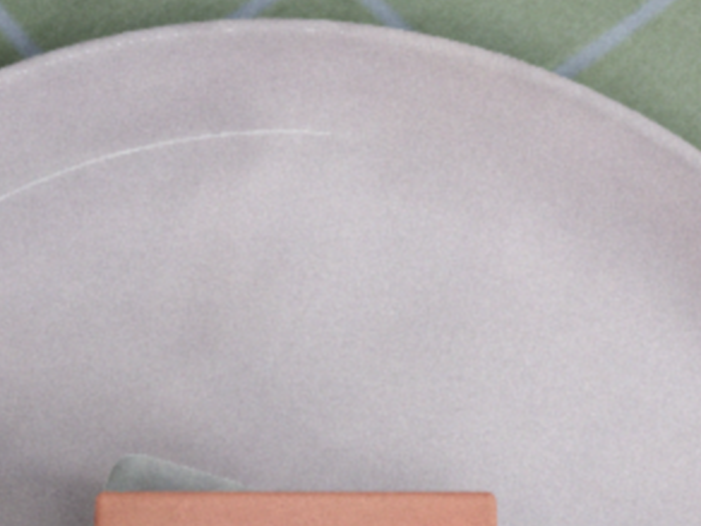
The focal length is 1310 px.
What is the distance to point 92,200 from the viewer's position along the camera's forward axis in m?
0.19

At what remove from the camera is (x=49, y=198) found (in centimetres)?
18.9

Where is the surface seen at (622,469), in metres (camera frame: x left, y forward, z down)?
(-0.037, 0.182, 0.028)

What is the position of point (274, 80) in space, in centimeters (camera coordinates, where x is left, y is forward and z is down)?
(1.1, 18.9, -2.6)

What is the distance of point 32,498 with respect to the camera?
0.571 ft

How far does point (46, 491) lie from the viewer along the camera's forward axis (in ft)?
0.57

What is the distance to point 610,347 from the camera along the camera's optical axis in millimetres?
188

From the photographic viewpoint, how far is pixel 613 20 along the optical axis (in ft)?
0.70

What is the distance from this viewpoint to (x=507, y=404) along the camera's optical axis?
0.603ft

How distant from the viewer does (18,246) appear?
0.613ft

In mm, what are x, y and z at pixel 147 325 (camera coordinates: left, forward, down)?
(29, 184, 9)

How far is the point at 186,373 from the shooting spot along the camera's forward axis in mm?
182
